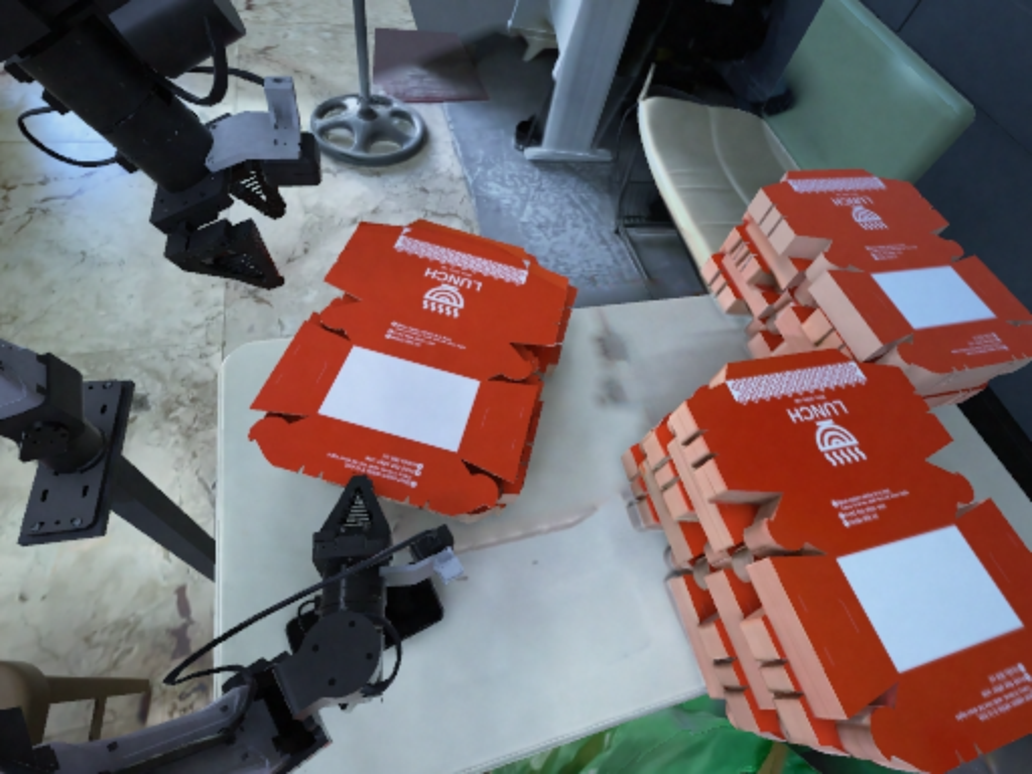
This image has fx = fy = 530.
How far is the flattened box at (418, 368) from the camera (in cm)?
64.8
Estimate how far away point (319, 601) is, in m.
0.475
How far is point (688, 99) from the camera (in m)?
1.861
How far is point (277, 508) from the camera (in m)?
0.655
